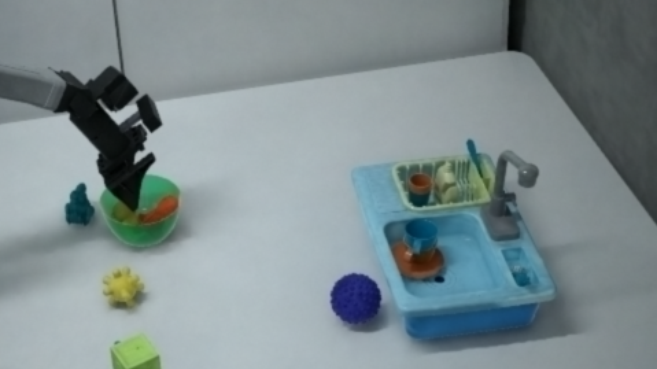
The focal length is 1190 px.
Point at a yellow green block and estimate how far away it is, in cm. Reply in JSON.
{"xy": [130, 365], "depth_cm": 168.6}
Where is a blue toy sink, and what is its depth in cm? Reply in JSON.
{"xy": [480, 257], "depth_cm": 208.3}
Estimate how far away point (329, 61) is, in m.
2.62
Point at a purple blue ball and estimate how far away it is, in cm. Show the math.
Location: (346, 295)
Endpoints: (355, 273), (355, 323)
Size in the image = 323 - 273 = 50 px
Actual size ≈ 8.4 cm
Distance from the camera = focal length · actual size / size in the image = 1190 · 8.4 / 50 = 199.9 cm
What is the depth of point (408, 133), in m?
2.46
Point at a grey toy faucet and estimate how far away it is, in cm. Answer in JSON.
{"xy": [493, 217], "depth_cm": 205.8}
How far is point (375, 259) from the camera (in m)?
2.15
